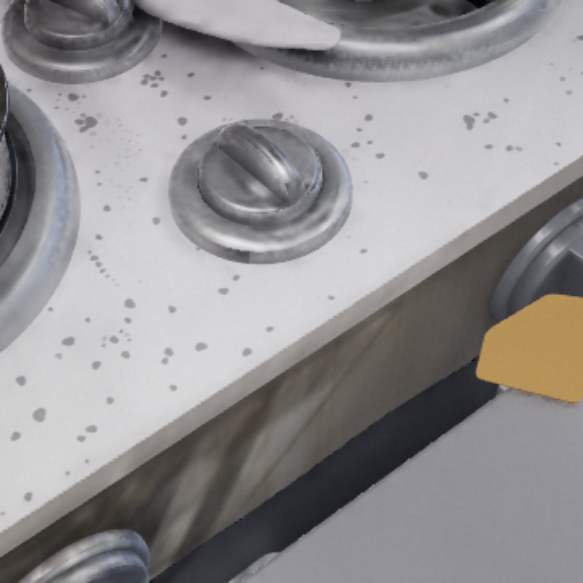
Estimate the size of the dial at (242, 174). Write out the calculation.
Real size ~ 3.5 cm
Endpoints: (199, 174), (321, 174)
Apparent size = 321 - 199 = 122 px
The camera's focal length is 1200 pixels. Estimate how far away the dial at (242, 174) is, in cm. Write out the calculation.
Distance = focal length * real size / apparent size = 1200 * 3.5 / 122 = 34.4 cm
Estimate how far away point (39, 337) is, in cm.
32.5
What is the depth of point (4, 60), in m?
0.39
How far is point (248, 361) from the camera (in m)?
0.32
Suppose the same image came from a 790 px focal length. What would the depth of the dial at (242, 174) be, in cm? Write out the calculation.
Distance = focal length * real size / apparent size = 790 * 3.5 / 122 = 22.7 cm
